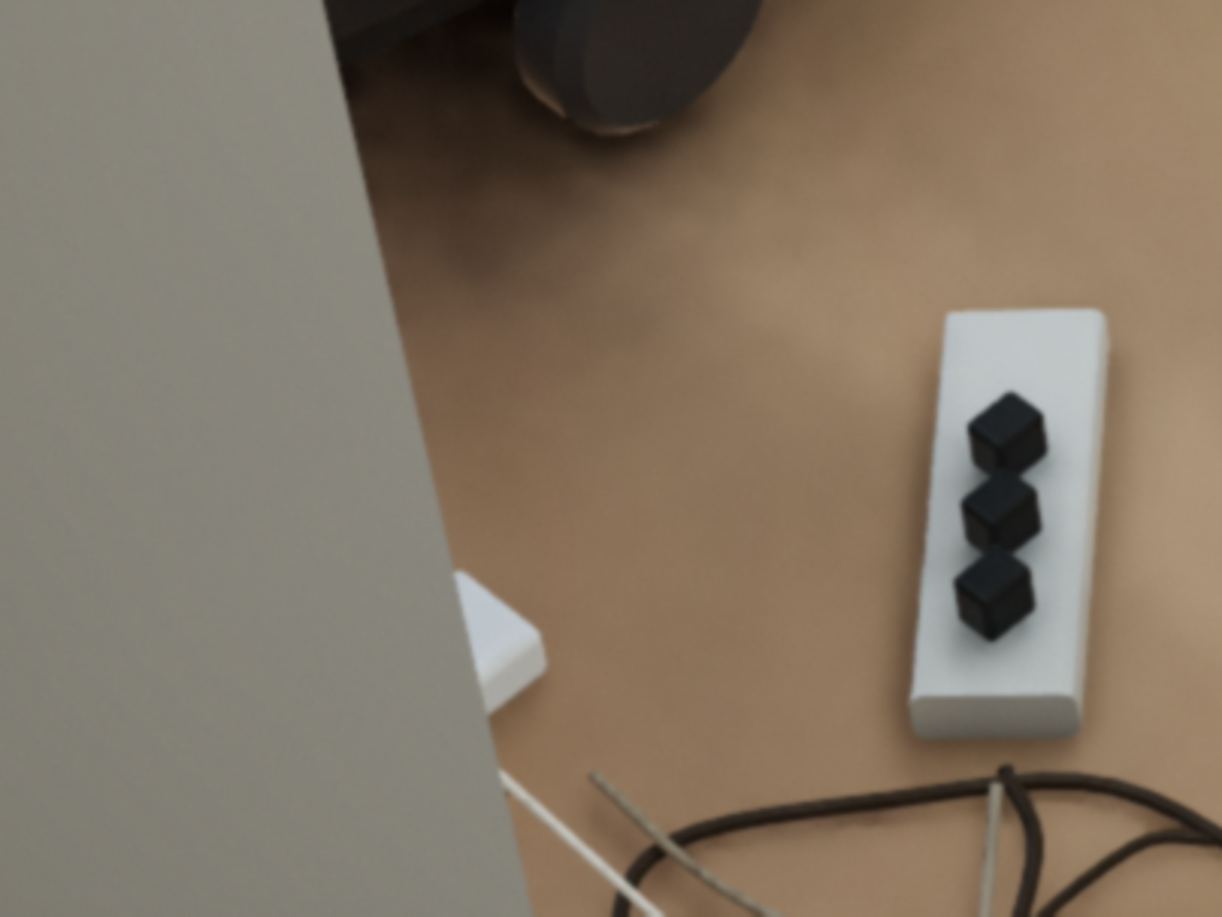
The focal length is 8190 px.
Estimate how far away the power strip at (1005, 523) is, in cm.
373.2
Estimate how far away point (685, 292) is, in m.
3.849
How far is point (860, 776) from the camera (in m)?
3.642
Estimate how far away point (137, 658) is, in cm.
163.7
